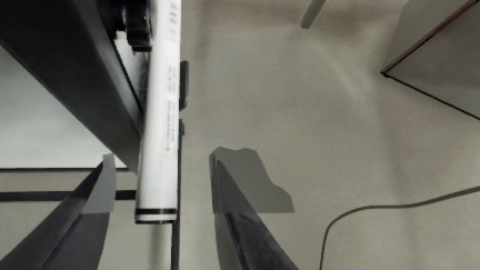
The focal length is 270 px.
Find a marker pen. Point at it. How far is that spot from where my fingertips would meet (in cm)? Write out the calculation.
Where the fingertips would meet: at (163, 170), depth ≈ 10.6 cm
Marker pen: at (165, 155), depth ≈ 10.4 cm
Forward = object depth − fingertip depth = 10.4 − 10.6 = -0.2 cm
Right of the fingertips ≈ 0.1 cm
Down from the fingertips ≈ -0.6 cm
Distance = √(forward² + right² + down²) = √((-0.2)² + 0.1² + (-0.6)²) = 0.6 cm
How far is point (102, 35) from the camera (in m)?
0.066
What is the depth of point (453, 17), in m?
0.800
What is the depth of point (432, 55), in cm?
92.6
